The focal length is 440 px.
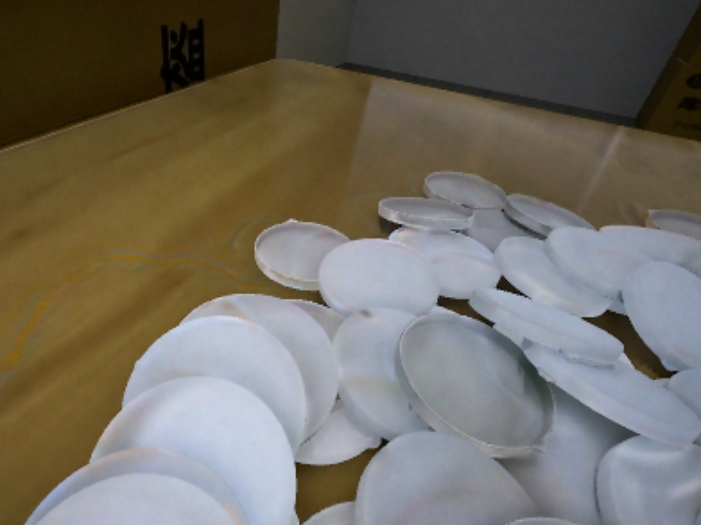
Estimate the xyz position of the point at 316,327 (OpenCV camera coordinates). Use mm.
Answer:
(-14, 22, 153)

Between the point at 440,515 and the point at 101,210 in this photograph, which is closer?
the point at 440,515

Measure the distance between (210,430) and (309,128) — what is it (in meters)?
0.33

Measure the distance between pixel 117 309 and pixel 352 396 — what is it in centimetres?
11.0

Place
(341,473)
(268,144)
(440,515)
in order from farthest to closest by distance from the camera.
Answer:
(268,144), (341,473), (440,515)

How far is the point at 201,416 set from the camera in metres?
0.11

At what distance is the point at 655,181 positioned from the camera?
16.33 inches

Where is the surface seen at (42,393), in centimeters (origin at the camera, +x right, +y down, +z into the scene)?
(-11.0, 4.7, 13.8)

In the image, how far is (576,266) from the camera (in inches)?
9.21

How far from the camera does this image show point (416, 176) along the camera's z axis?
348mm

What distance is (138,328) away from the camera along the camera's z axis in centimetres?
17.1

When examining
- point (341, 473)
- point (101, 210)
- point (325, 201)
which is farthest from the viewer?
point (325, 201)

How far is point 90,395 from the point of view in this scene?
0.466 feet

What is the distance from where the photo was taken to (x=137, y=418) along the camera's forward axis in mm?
111

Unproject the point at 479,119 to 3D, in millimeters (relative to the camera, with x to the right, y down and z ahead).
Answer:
(125, -151, 497)

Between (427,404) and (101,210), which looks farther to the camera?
(101,210)

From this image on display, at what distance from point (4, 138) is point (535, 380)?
1.334 feet

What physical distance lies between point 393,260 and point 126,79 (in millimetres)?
379

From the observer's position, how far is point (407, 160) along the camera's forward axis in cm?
37.2

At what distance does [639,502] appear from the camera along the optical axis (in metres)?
0.14

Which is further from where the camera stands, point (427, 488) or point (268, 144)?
point (268, 144)

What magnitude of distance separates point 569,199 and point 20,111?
0.44m

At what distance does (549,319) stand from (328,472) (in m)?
0.10
